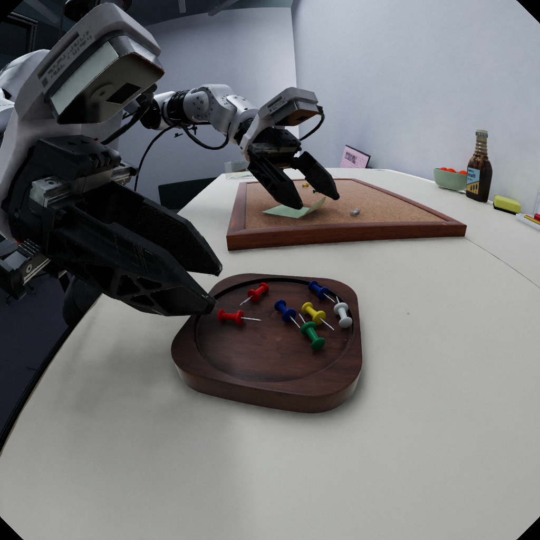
distance to the pale green bowl near <453, 178> minus distance to the yellow sponge near <505, 204>: 165 mm.
the surface at <222, 225> camera distance: 325 mm.
distance camera to the green pushpin near <307, 328>: 115 mm.
farther from camera (the white pushpin near <346, 322> vs the dark sauce bottle near <475, 183>): The dark sauce bottle.
